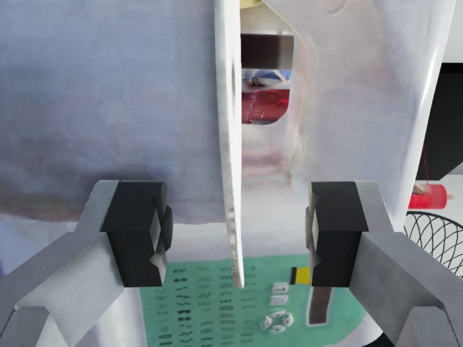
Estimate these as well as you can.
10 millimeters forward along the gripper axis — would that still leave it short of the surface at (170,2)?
Yes
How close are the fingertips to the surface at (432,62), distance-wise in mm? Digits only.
199
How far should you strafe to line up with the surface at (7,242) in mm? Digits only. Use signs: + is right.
-140
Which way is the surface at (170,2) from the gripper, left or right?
left
